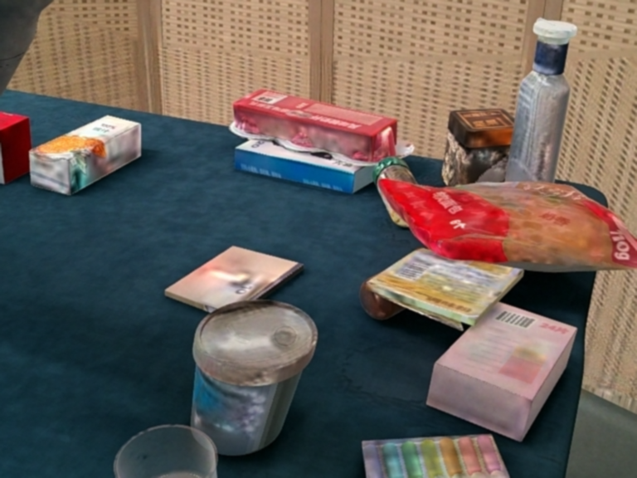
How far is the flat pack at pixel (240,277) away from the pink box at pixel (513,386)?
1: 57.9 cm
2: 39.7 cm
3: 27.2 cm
3: 27.2 cm
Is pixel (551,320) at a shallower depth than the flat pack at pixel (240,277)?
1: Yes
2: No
1: Yes
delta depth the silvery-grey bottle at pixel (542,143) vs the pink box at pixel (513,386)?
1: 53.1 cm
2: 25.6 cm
2: 25.6 cm
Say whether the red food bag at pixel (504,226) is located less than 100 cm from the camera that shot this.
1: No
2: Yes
2: Yes
